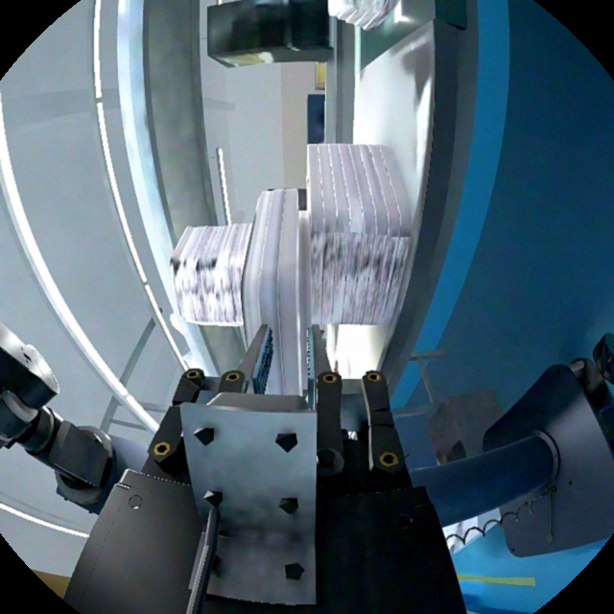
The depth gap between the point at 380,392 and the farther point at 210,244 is 45.1 centimeters.
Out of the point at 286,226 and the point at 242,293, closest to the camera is the point at 242,293.
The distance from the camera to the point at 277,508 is 4.4 centimeters.
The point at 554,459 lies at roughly 36.6 centimeters from the camera.
